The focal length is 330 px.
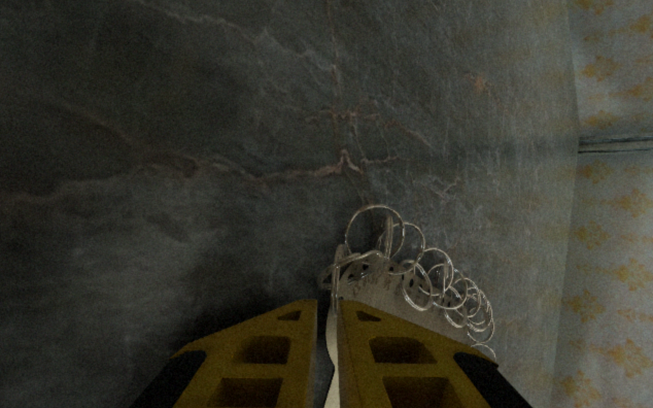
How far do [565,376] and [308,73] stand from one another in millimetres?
730

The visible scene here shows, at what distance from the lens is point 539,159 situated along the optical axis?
1.239 feet

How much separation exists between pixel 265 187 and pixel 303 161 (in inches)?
0.65

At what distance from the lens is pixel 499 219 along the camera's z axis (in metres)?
0.266

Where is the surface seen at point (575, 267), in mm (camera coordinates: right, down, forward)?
(486, 123, 643)

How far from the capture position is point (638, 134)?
0.646 m

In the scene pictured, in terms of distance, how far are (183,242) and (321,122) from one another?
0.057m

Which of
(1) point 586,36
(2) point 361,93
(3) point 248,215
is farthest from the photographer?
(1) point 586,36

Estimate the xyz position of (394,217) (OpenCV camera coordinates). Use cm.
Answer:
(3.0, 0.6, 14.4)

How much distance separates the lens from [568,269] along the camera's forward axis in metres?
0.648

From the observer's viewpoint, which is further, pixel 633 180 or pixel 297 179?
pixel 633 180

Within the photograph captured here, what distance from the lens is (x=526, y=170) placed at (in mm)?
333

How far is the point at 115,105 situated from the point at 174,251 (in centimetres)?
3.2

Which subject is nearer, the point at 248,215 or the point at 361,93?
the point at 248,215

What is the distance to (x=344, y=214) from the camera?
0.386 ft

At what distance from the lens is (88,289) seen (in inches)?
2.44

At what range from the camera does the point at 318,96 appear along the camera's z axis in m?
0.105
